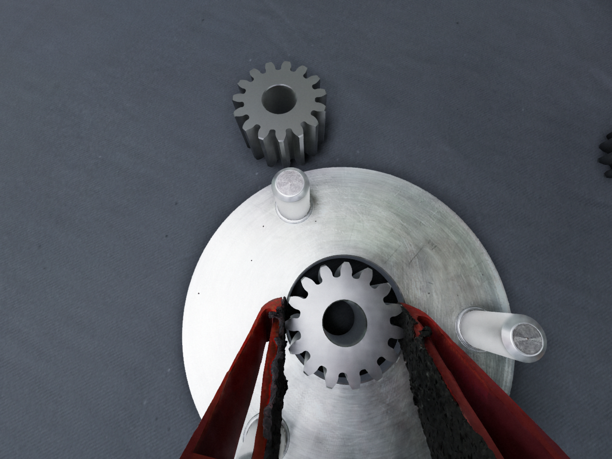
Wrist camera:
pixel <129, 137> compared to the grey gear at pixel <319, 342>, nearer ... The grey gear at pixel <319, 342>
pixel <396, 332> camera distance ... 8.9 cm
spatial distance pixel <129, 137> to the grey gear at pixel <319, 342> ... 14.3 cm
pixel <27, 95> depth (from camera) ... 14.9 cm
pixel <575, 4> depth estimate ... 15.9 cm
